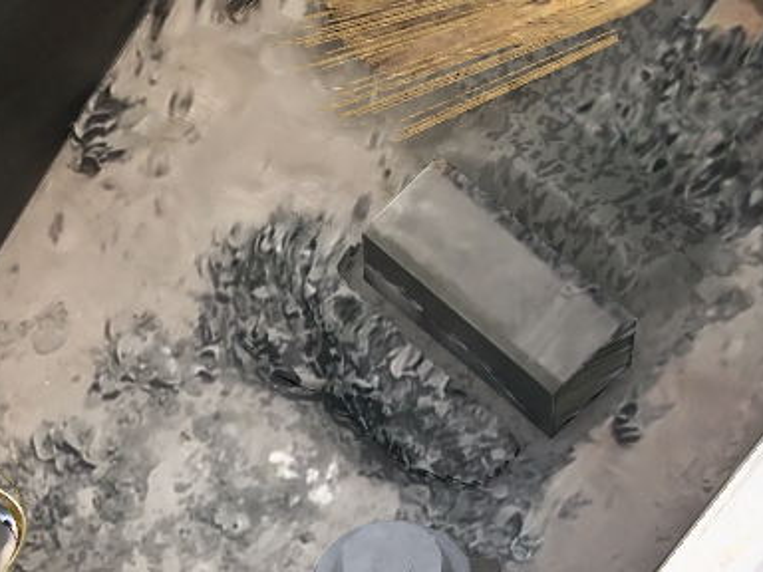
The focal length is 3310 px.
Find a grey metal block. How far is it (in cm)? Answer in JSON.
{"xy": [444, 241], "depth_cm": 246.1}
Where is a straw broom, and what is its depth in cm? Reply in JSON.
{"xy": [386, 36], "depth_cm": 261.0}
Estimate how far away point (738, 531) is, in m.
2.395
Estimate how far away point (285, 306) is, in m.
2.518
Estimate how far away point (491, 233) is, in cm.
246.1
